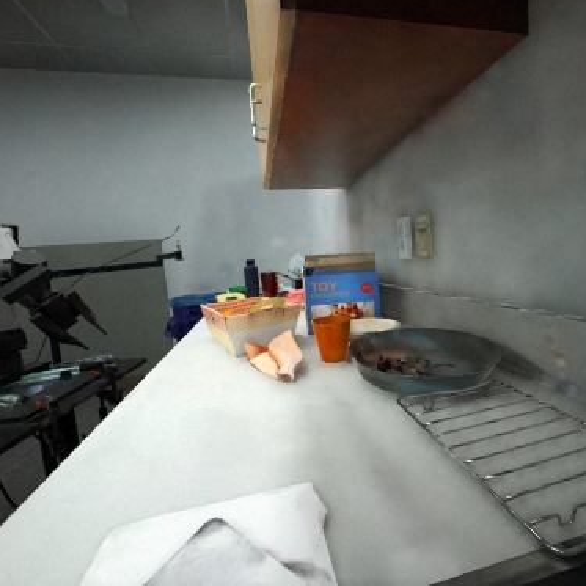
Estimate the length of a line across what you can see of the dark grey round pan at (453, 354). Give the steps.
Physical span: about 23.2 cm
Edges: (353, 361), (499, 361)
Span in the image = 499 - 353 = 146 px
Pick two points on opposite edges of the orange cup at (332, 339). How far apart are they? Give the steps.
Physical span: about 6.3 cm
Edges: (315, 339), (348, 339)
Span in the image = 348 - 315 = 33 px
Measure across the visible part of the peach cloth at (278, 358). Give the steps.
Physical span: about 10.1 cm
Edges: (252, 366), (301, 352)
Span in the image = sqrt((301 - 252)^2 + (366 - 352)^2) = 51 px
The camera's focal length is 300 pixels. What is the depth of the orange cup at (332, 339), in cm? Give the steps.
Depth = focal length * physical span / span in the image = 300 * 6.3 / 33 = 57.3 cm
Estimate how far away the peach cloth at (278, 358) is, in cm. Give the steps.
Depth = focal length * physical span / span in the image = 300 * 10.1 / 51 = 59.4 cm
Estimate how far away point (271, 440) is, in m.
0.348
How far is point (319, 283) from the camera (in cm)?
79.9
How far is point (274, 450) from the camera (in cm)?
33.0
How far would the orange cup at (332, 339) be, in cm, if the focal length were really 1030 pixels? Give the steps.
Depth = focal length * physical span / span in the image = 1030 * 6.3 / 33 = 196.6 cm
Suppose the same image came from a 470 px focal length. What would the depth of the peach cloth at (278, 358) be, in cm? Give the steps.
Depth = focal length * physical span / span in the image = 470 * 10.1 / 51 = 93.1 cm
